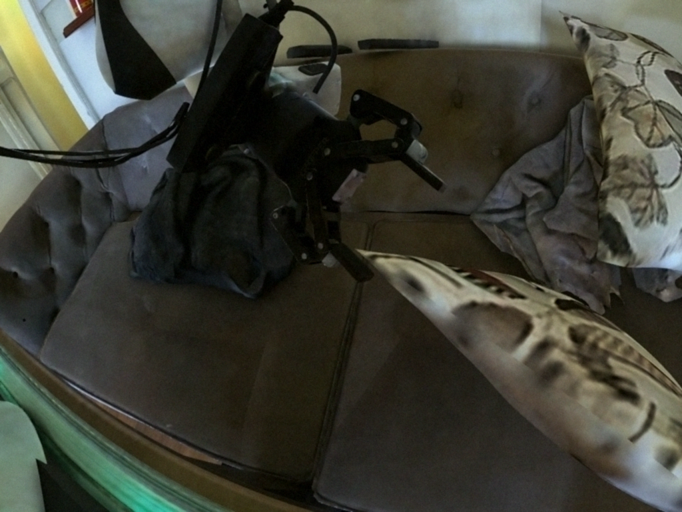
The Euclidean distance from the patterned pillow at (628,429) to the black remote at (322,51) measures 29.2 in.
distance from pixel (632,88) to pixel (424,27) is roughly 19.0 in
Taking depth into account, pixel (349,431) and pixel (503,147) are 23.0 in apart.
